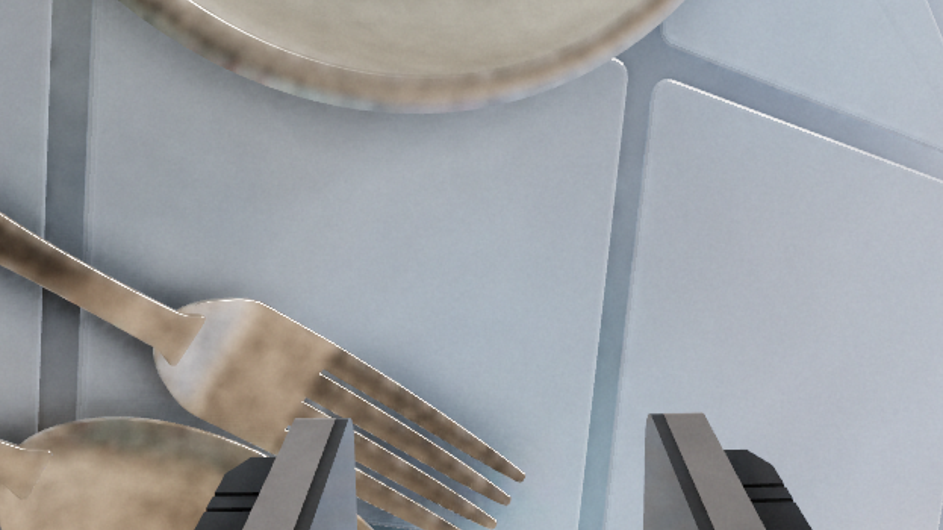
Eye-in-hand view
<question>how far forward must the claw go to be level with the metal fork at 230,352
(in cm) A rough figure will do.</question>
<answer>7 centimeters</answer>
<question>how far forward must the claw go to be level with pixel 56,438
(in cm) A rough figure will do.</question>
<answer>6 centimeters</answer>
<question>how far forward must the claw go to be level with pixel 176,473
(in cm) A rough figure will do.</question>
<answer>7 centimeters</answer>
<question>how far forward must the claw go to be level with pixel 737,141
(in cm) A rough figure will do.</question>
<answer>12 centimeters</answer>
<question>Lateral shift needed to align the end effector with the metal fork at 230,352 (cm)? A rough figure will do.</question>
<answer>5 centimeters to the left</answer>
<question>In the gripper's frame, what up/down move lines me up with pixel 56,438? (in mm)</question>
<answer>13 millimeters down</answer>
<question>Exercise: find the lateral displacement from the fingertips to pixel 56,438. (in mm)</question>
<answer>74 millimeters to the left</answer>
